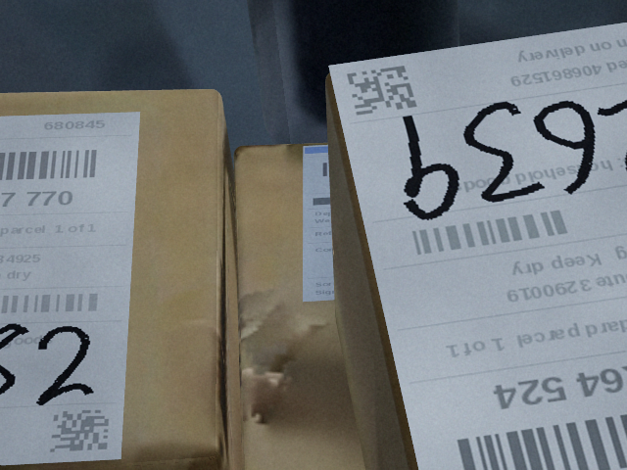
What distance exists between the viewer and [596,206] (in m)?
0.386

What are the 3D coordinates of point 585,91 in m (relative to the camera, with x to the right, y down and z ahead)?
(0.056, -0.030, 0.405)

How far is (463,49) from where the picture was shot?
0.414m

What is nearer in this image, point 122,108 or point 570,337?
point 570,337

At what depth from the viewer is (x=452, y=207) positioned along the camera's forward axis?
0.387 m

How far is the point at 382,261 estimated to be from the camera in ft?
1.243

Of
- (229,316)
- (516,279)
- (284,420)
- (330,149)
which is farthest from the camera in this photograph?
(229,316)

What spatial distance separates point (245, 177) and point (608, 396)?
0.581 feet

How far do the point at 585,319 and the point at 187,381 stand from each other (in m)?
0.122

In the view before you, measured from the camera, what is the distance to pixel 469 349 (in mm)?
365

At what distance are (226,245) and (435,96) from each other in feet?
0.385

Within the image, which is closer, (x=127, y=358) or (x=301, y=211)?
(x=127, y=358)

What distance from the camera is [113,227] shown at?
496mm

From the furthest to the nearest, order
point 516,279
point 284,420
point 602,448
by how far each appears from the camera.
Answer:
point 284,420, point 516,279, point 602,448

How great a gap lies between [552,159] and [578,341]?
45mm

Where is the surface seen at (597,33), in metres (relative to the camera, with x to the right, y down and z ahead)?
(0.060, -0.043, 0.416)

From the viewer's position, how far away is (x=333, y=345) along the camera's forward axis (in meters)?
0.478

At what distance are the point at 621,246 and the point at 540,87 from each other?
0.146 ft

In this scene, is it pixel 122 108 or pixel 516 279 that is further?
pixel 122 108

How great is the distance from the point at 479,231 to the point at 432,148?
0.024 meters

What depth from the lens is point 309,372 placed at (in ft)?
1.551

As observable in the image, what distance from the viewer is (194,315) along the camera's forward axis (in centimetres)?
47.3

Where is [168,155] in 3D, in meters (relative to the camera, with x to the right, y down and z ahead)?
(-0.038, -0.021, 0.515)
